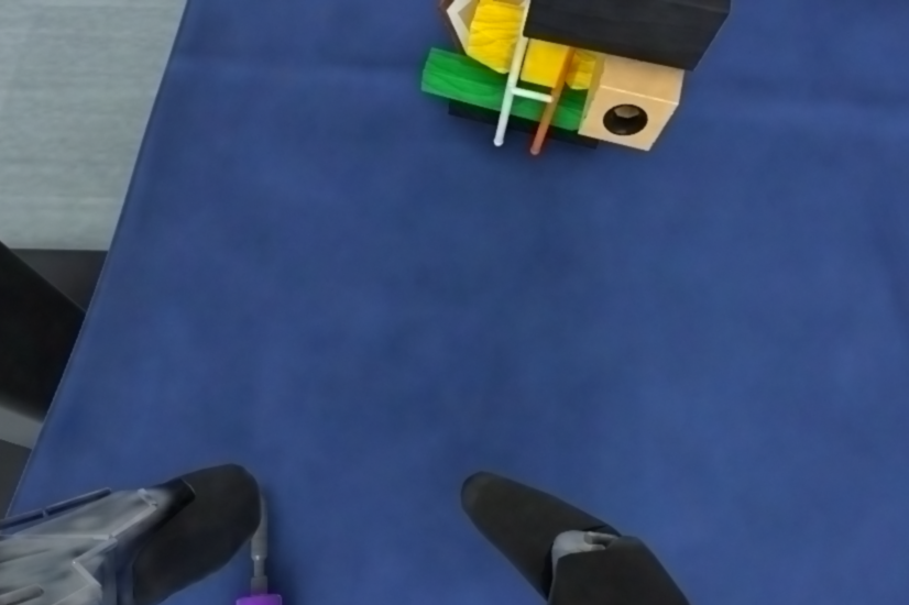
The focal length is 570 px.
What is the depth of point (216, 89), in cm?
26.0
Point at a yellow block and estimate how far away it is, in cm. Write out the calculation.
Position in the image: (499, 32)
Edge pixels: (470, 29), (517, 41)
Size in the image = sqrt((517 - 470)^2 + (41 - 29)^2) = 49 px
Physical size: about 1.7 cm
Depth = focal length * physical size / size in the image = 570 * 1.7 / 49 = 19.8 cm
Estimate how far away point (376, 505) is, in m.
0.195
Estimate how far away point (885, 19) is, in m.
0.272
